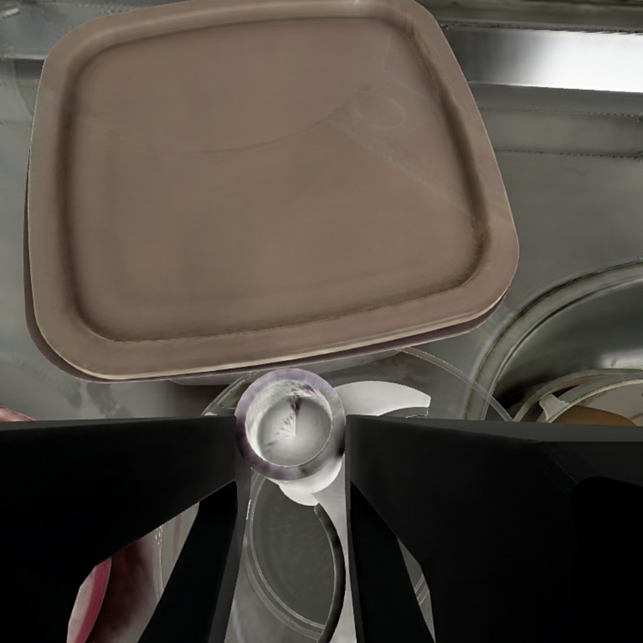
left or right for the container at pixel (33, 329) Left, I think.
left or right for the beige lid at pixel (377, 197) Right, I think.
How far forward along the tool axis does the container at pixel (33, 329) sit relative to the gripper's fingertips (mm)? 67 mm.
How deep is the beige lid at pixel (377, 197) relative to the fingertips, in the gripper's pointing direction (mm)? 96 mm forward.
